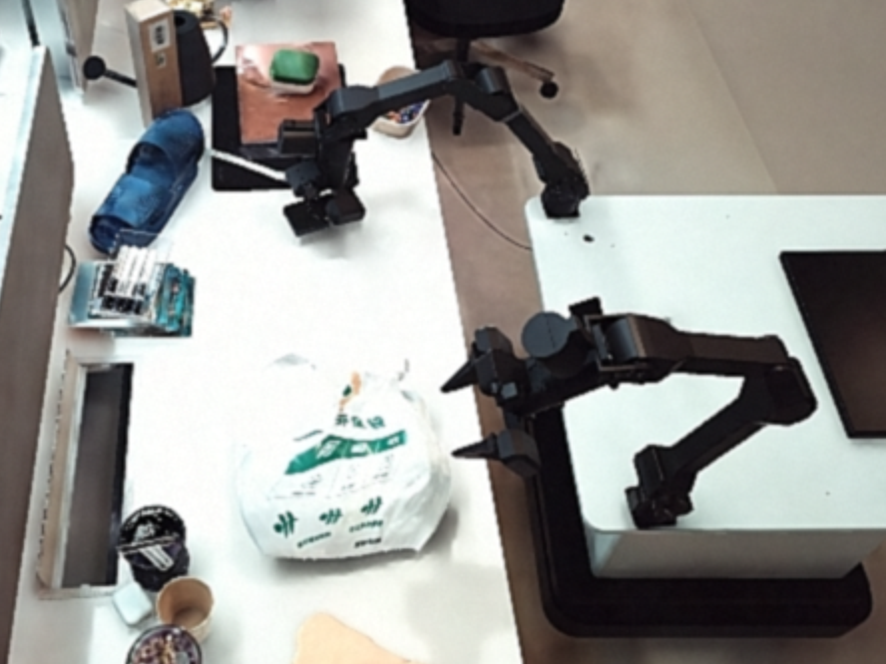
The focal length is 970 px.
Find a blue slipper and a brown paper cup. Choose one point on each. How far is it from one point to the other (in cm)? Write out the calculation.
Blue slipper: at (138, 204), depth ~ 176.2 cm
Brown paper cup: at (188, 599), depth ~ 134.8 cm
Difference in the image plane ~ 58.4 cm
Depth difference = 176.2 - 134.8 = 41.4 cm
Total distance = sqrt(difference in the image plane**2 + depth difference**2) = sqrt(58.4**2 + 41.4**2) = 71.6 cm
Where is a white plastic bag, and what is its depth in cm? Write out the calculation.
Pixel: (320, 463)
Opposite edges: (235, 463), (440, 443)
Apparent size = sqrt((440 - 235)**2 + (463 - 443)**2) = 206 px
Real size ~ 30.2 cm
Depth = focal length * real size / apparent size = 970 * 30.2 / 206 = 142.2 cm
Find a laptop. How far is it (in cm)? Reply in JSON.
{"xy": [879, 371], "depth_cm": 163.2}
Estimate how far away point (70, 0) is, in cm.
183.8
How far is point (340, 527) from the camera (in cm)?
136.4
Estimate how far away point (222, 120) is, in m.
1.985
